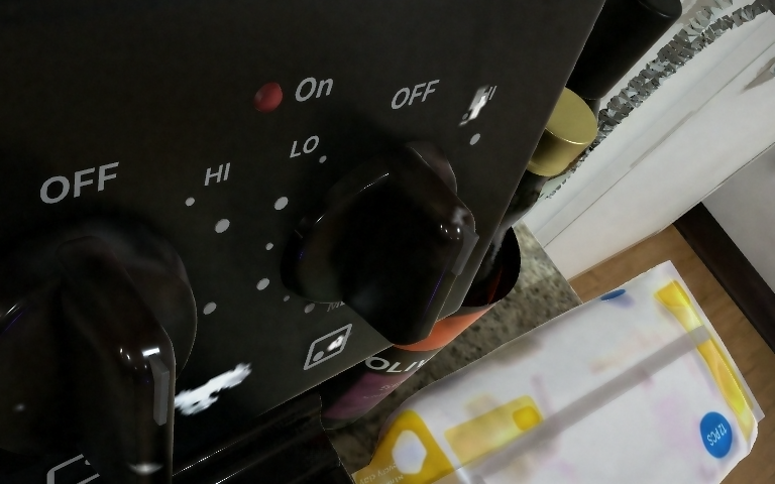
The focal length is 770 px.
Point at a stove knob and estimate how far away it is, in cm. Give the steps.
Position in the image: (400, 241)
Edges: (349, 307), (432, 142)
Span in the image = √((432 − 349)² + (307 − 142)²) = 185 px
True span ≈ 4.6 cm
Depth = focal length × true span ÷ span in the image = 770 × 4.6 ÷ 185 = 19.1 cm
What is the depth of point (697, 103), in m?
0.851
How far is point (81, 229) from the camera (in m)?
0.124
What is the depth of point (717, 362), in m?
0.555
